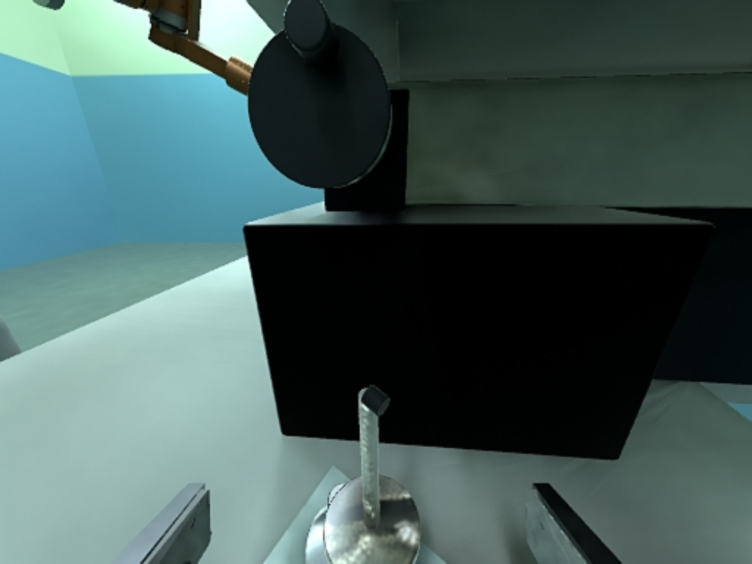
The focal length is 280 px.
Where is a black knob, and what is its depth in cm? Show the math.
Pixel: (325, 121)
Opposite edges: (255, 61), (388, 138)
Size in pixels = √((388 − 255)² + (138 − 61)²) = 154 px
Physical size ≈ 5.0 cm
Depth = focal length × physical size ÷ size in pixels = 280 × 5.0 ÷ 154 = 9.1 cm
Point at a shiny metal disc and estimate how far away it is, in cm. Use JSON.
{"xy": [387, 525], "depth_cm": 9.9}
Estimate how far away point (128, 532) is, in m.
0.127
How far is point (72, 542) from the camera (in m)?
0.124
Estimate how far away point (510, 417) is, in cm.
15.2
